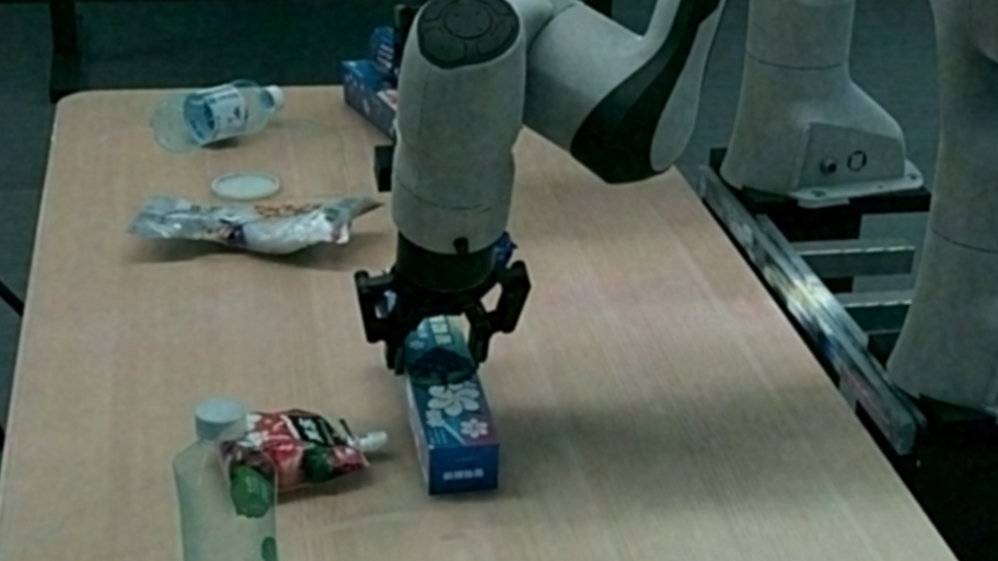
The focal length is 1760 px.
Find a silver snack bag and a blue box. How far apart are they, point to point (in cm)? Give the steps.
Silver snack bag: pixel (287, 228), depth ≈ 170.8 cm
Blue box: pixel (448, 432), depth ≈ 133.6 cm
Offset in the image plane ≈ 27.5 cm
Depth offset = 170.8 − 133.6 = 37.2 cm
Total distance = √(offset in the image plane² + depth offset²) = √(27.5² + 37.2²) = 46.3 cm
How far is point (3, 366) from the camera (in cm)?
303.4
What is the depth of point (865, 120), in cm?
189.6
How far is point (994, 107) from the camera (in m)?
1.41
